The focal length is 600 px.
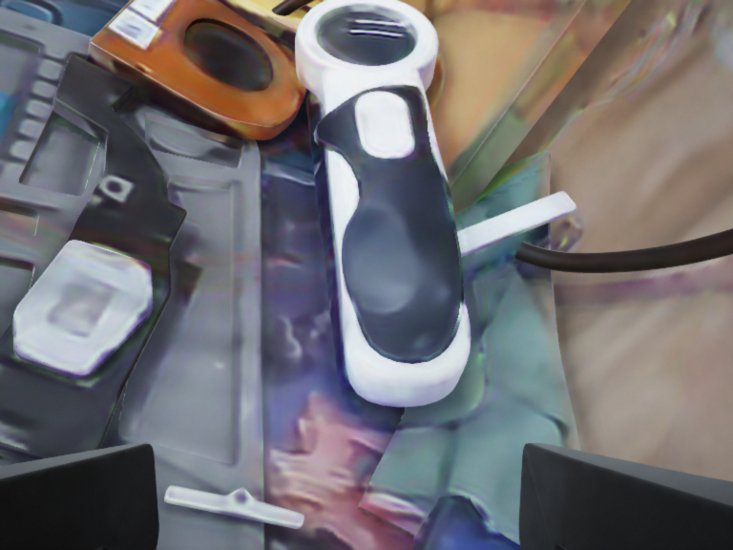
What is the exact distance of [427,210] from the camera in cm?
15.6

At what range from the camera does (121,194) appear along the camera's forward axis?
144mm

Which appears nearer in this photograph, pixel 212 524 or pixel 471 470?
pixel 212 524

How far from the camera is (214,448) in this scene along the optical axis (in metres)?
0.13

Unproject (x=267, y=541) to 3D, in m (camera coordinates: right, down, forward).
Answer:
(-0.020, 0.054, 0.121)

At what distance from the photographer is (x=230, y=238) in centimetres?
16.1

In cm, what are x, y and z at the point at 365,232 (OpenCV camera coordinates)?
(0.0, -1.1, 15.1)

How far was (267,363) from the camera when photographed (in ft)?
0.48

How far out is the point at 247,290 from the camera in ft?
0.49

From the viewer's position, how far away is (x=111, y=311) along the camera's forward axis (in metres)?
0.12

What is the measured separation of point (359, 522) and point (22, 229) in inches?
3.93

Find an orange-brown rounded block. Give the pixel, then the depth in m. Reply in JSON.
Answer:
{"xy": [205, 65], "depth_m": 0.186}

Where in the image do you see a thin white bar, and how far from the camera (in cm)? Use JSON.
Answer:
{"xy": [242, 499], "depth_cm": 11.6}

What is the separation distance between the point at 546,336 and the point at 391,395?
0.192 feet

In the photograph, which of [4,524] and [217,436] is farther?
[217,436]

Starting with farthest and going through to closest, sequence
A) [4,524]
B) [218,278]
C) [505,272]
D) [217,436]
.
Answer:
[505,272] → [218,278] → [217,436] → [4,524]

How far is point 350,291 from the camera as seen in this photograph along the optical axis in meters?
0.14

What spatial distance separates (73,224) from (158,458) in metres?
0.06
